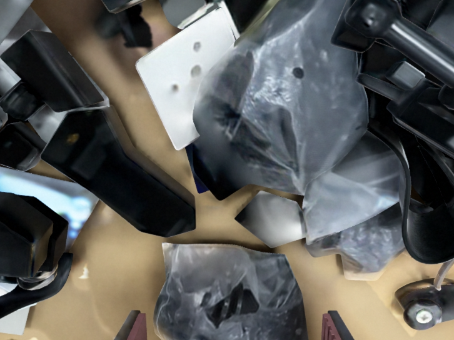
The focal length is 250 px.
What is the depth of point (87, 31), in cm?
14.5
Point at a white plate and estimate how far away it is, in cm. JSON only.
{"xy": [212, 35], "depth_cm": 12.1}
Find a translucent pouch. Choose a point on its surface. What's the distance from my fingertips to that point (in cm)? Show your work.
Where the fingertips would meet: at (233, 306), depth ~ 12.9 cm
Translucent pouch: at (364, 174), depth ~ 12.2 cm
Ahead = object depth - fingertip depth = 12.2 - 12.9 = -0.7 cm
Right of the fingertips ~ 6.5 cm
Down from the fingertips ~ -7.0 cm
Distance = sqrt(ahead**2 + right**2 + down**2) = sqrt((-0.7)**2 + 6.5**2 + (-7.0)**2) = 9.6 cm
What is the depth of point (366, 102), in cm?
11.4
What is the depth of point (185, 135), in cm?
13.0
